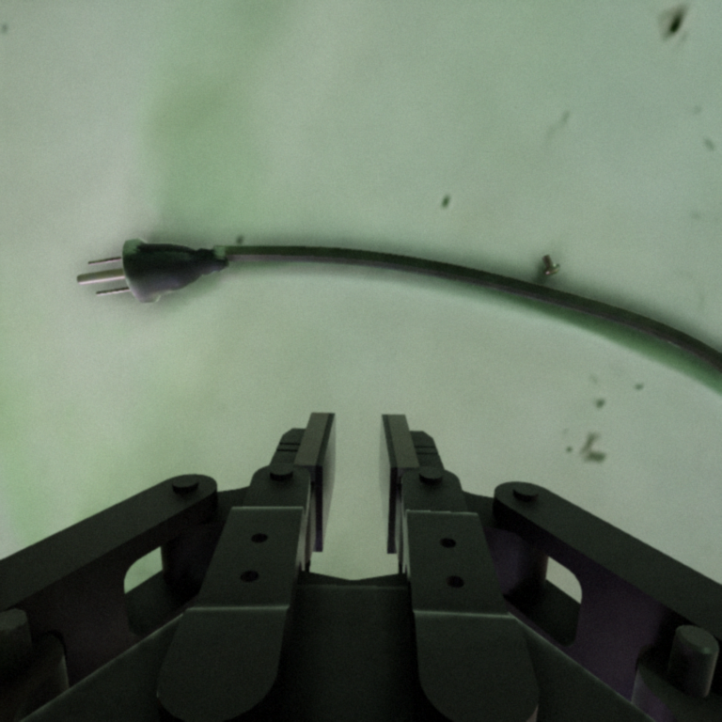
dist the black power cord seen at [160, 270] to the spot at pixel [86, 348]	2.5 inches.
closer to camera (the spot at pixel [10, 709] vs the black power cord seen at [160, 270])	The spot at pixel [10, 709].
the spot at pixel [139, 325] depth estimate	9.6 inches.
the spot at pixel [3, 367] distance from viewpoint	9.8 inches.
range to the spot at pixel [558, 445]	9.9 inches.
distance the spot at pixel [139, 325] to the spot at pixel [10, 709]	7.7 inches.
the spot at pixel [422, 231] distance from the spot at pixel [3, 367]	8.0 inches.
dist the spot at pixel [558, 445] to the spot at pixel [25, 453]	10.1 inches.
